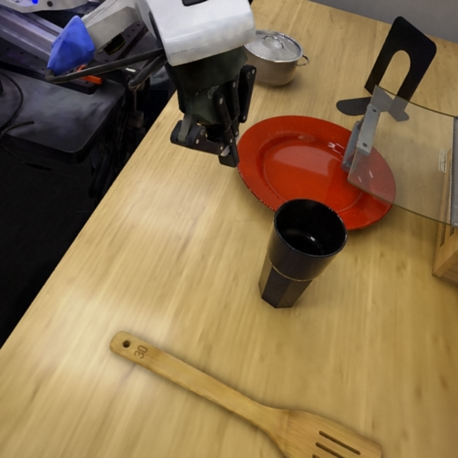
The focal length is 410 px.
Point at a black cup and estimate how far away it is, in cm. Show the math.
Pixel: (313, 230)
Opposite edges: (270, 232), (321, 273)
Size in the image = √((321 − 270)² + (273 − 232)²) = 65 px
True size ≈ 7.1 cm
Depth = focal length × true size / size in the image = 410 × 7.1 / 65 = 44.8 cm
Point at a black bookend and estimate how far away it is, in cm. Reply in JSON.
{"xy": [403, 39], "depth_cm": 75.7}
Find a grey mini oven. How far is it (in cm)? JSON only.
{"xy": [380, 148], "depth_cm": 63.5}
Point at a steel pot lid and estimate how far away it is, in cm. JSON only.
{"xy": [268, 42], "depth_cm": 81.7}
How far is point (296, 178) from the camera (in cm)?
65.8
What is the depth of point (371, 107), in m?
0.687
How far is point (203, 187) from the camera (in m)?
0.617
